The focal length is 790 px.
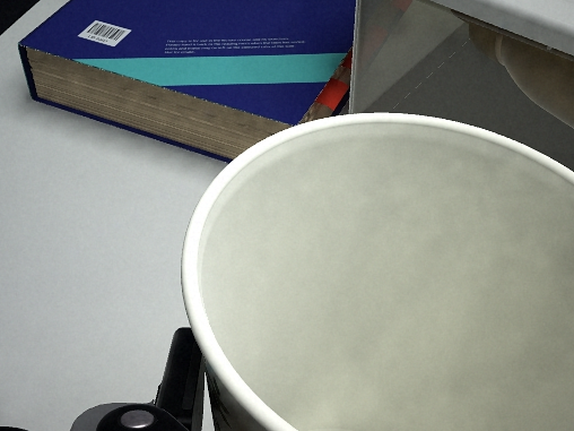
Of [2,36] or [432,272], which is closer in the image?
[432,272]

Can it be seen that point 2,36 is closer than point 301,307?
No

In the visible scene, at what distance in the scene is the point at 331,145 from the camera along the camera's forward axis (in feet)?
0.543

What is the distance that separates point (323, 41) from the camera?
1.561ft

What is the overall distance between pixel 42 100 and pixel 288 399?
34.8 centimetres

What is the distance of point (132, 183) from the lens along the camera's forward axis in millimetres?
451

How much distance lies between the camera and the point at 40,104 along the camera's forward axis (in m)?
0.500

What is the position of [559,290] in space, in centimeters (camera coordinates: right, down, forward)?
(5.7, 1.6, 16.6)

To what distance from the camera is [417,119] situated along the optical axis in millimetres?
166

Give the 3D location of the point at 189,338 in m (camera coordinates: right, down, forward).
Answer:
(-0.019, 0.024, 0.150)

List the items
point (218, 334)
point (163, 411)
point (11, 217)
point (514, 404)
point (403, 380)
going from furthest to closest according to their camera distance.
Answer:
point (11, 217) > point (403, 380) > point (514, 404) > point (218, 334) > point (163, 411)

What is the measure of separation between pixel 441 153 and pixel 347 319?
0.054 m

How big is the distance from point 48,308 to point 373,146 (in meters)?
0.266

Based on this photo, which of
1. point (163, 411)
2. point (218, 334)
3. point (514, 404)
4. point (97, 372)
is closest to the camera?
point (163, 411)

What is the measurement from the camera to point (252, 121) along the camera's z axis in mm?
437

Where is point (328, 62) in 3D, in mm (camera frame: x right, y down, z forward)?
(24, -89, 461)

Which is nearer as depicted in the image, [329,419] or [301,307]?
[301,307]

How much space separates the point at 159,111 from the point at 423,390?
29.6 cm

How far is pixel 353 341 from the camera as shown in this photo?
8.17 inches

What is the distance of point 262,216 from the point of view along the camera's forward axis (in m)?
0.165

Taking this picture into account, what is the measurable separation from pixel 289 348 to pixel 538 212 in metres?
0.072

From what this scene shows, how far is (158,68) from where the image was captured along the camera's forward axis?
455mm

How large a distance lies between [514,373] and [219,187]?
8.5 centimetres
